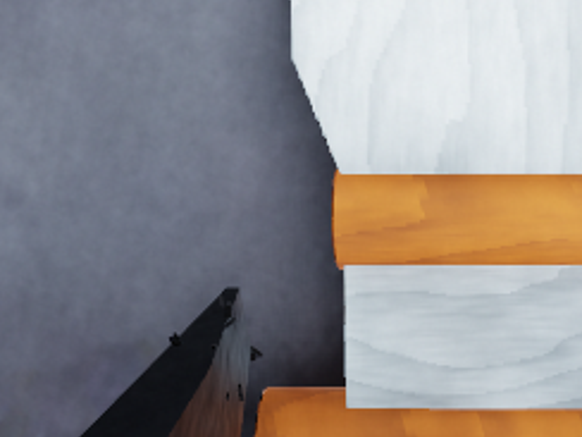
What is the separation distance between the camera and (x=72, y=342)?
153 millimetres

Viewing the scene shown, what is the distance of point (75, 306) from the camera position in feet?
0.50

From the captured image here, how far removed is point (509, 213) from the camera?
12.4 cm

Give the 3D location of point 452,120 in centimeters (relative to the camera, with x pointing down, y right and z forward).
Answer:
(-1.2, 2.0, 12.7)

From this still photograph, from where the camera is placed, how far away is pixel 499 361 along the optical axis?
130mm

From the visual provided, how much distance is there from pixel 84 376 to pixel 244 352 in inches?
1.48

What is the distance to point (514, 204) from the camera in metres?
0.12

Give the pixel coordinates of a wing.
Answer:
(461, 32)

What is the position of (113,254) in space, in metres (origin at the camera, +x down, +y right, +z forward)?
(0.005, -0.024, 0.150)

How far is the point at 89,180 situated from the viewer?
0.15 meters

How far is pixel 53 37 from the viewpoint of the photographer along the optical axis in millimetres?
145

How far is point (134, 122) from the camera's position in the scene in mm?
146
